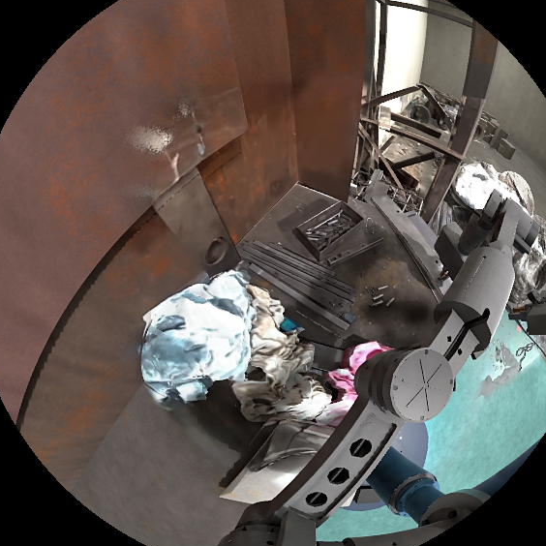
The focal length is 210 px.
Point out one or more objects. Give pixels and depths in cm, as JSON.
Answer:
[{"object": "beige cloth", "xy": [283, 397], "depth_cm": 37.1}, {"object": "grey tool tray", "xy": [307, 245], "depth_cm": 55.5}, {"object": "long grey steel plate", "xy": [429, 263], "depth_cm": 48.3}, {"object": "light blue cloth", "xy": [176, 344], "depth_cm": 40.9}]

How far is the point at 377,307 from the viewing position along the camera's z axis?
0.469 m

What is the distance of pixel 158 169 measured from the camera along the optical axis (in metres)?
0.239

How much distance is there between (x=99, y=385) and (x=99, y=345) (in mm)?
125

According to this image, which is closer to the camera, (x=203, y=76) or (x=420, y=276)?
(x=203, y=76)

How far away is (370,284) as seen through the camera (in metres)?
0.500

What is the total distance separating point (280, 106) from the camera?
0.415 metres

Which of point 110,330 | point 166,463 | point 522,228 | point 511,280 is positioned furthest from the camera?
point 166,463

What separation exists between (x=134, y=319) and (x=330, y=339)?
41.3 cm

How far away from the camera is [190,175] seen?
313 mm

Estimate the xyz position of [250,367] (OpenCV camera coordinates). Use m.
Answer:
(-0.052, 0.209, 0.444)

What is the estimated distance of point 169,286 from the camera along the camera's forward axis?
1.312ft

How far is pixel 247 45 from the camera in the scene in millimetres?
239

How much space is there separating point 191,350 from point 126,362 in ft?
0.530

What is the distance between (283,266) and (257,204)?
187 mm

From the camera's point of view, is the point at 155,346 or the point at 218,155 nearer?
the point at 218,155

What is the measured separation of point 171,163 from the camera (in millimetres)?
250

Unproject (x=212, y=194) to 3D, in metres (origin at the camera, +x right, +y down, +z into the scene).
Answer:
(-0.129, -0.165, 0.419)
